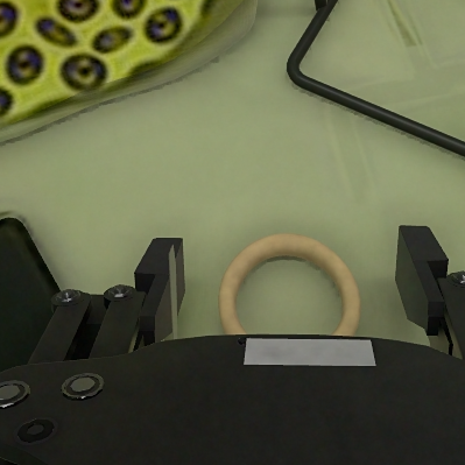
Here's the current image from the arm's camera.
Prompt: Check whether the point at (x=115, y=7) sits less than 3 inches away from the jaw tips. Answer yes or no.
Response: no

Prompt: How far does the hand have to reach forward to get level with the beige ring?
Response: 0.6 inches

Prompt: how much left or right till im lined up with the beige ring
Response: 0.3 inches right

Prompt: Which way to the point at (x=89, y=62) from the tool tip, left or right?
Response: left

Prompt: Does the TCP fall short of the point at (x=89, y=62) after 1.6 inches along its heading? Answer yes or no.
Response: yes

